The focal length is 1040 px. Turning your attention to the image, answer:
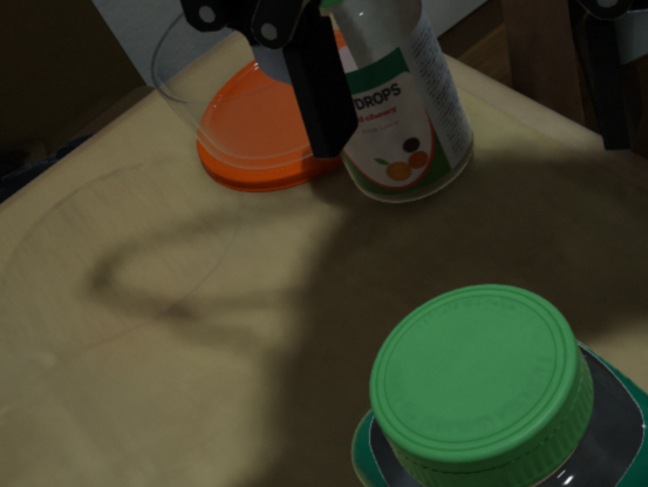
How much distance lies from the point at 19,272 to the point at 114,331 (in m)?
0.124

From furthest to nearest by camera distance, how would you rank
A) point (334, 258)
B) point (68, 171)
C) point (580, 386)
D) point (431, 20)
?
point (431, 20), point (68, 171), point (334, 258), point (580, 386)

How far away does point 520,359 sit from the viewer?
0.891 ft

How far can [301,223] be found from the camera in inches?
25.59

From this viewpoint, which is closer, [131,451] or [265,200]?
[131,451]

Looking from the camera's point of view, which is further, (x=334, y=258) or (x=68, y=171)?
(x=68, y=171)

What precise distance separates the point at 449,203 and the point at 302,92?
0.320 meters

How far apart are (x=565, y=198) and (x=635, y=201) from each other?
39mm

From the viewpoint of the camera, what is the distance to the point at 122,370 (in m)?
0.624

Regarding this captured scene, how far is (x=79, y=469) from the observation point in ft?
1.913

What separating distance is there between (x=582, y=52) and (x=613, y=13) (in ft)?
2.334

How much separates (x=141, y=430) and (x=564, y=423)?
36.7 cm

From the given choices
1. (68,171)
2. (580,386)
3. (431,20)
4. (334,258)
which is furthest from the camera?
(431,20)

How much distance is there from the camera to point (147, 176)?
0.753m

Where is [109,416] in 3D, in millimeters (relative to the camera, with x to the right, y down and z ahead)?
(-125, 100, 602)

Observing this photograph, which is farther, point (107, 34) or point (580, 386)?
point (107, 34)

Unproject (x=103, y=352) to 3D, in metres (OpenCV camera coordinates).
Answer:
(-0.137, 0.068, 0.642)

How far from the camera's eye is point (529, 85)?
0.738m

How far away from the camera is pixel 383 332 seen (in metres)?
0.562

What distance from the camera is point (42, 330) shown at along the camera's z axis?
68.0cm

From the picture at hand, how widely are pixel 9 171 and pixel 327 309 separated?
986 millimetres

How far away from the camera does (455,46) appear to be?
6.735 feet

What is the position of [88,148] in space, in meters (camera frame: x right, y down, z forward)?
(-0.185, -0.074, 0.811)
